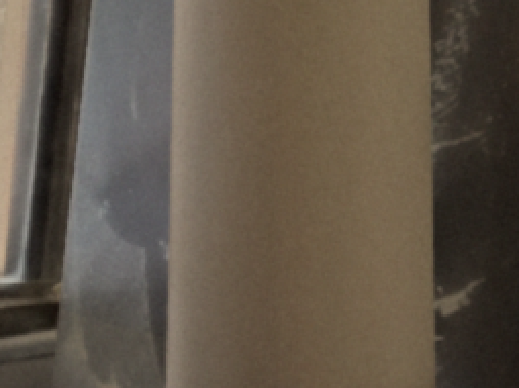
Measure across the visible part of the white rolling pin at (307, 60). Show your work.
True size ≈ 8.3 cm
Endpoints: (172, 60), (430, 60)
Size in the image = 430 - 172 = 258 px
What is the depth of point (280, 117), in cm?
12.6
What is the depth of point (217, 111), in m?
0.13
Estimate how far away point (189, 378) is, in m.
0.13
